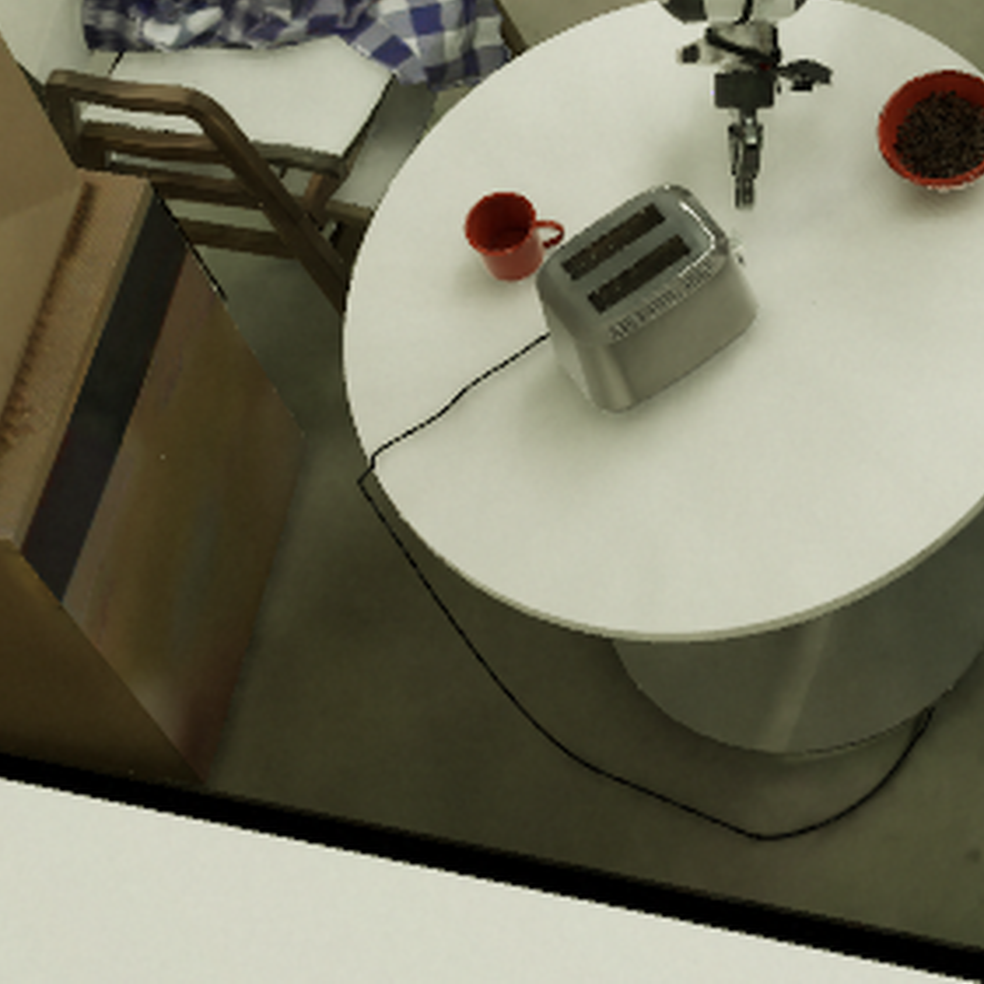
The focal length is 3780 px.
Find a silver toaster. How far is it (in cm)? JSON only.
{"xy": [632, 281], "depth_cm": 453.5}
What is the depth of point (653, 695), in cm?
522.4
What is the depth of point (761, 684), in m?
5.189
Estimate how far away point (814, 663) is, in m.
5.186
